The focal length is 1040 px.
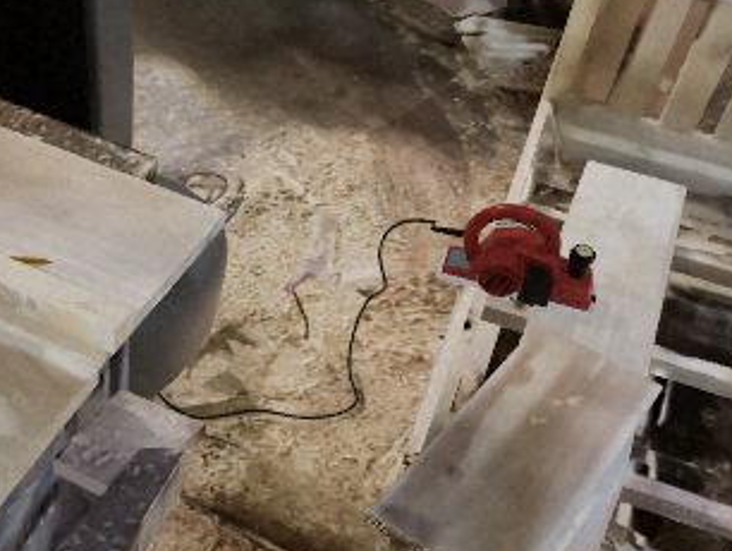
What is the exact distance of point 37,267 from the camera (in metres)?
1.031

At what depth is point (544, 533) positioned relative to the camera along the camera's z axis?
1.433 metres

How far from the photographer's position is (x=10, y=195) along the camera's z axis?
1.106m

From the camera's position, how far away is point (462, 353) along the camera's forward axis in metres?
1.719

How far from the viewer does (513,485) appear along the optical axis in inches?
58.75

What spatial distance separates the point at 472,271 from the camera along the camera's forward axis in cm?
182.4

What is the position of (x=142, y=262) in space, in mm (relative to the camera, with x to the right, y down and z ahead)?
(-232, -14, 1064)

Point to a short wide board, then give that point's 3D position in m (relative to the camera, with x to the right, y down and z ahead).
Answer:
(532, 463), at (0.237, 0.272, 1.528)

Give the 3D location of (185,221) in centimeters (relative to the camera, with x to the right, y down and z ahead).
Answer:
(-19.7, -5.8, 112.4)

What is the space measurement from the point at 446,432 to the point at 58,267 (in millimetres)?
715

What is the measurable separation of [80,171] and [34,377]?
0.332 m

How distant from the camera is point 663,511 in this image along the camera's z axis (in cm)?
164.8

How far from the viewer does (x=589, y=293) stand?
1.806m
